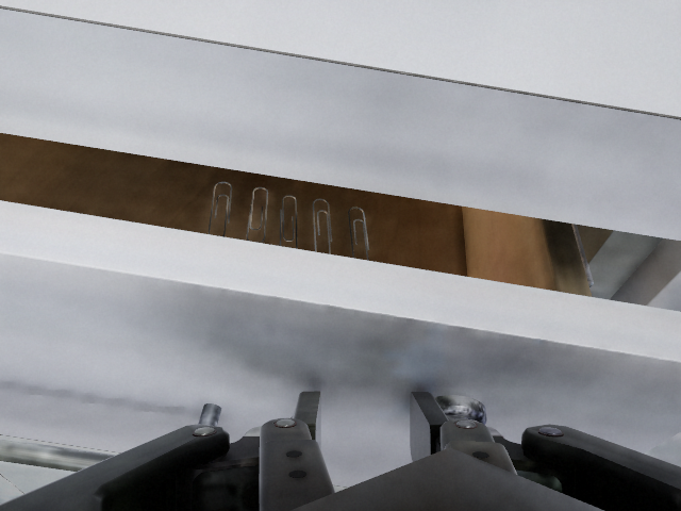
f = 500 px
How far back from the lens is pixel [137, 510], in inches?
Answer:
About 3.7 in.
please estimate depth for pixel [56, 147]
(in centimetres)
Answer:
Close to 31.7 cm.
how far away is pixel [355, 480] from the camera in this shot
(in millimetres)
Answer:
Approximately 239 mm.
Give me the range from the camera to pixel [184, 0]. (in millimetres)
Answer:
Roughly 126 mm.
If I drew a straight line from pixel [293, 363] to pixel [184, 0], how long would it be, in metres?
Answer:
About 0.107 m, straight-line.
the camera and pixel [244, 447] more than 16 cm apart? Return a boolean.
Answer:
false
